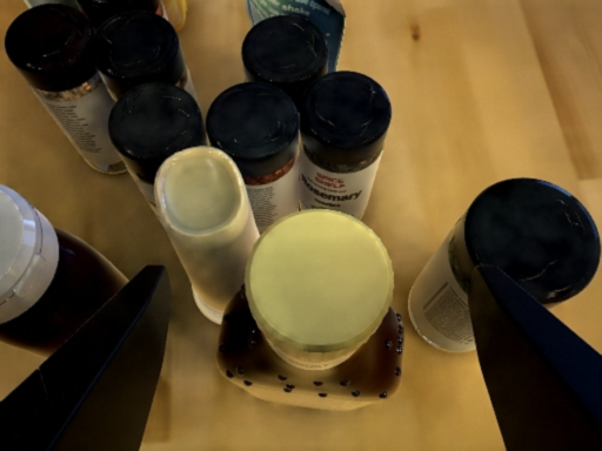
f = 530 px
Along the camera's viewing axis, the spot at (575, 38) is 16.4 inches out.
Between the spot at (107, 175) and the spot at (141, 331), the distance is 11.6 inches.
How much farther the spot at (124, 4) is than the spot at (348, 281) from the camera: 6.0 inches.
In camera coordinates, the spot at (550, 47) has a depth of 16.2 inches.
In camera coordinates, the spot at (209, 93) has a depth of 15.6 inches.
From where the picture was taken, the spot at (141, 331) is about 3.9 inches away.
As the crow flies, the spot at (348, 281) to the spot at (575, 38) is 15.2 inches.
